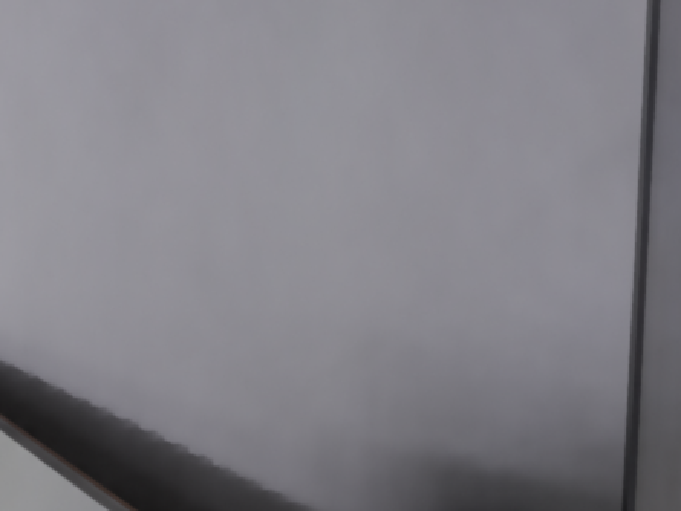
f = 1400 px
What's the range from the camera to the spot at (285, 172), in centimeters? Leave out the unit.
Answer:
14.5
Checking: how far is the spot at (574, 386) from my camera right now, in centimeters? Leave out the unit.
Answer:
10.8
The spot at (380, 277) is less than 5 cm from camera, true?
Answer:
No
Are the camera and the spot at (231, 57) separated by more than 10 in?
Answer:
No
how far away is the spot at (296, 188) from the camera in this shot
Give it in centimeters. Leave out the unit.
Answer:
14.3
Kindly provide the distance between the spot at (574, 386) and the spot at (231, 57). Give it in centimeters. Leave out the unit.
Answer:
6.4
